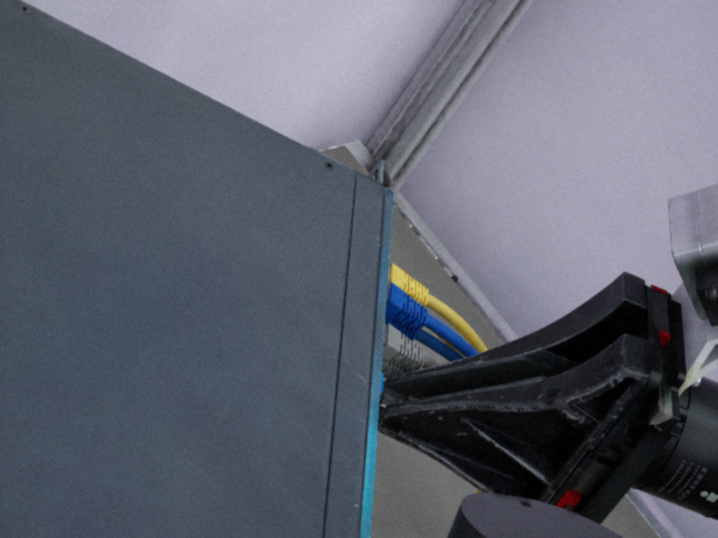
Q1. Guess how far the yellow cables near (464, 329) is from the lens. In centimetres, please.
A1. 100.1 centimetres.

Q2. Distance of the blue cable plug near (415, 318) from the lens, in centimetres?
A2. 97.3 centimetres.

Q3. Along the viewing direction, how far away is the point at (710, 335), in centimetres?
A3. 88.4 centimetres.

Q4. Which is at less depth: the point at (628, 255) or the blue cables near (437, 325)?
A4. The blue cables near (437, 325).

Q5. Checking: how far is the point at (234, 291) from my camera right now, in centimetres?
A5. 88.9 centimetres.

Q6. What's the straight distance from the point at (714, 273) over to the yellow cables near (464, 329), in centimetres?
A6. 17.0 centimetres.

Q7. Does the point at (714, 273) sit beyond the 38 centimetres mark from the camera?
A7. Yes.

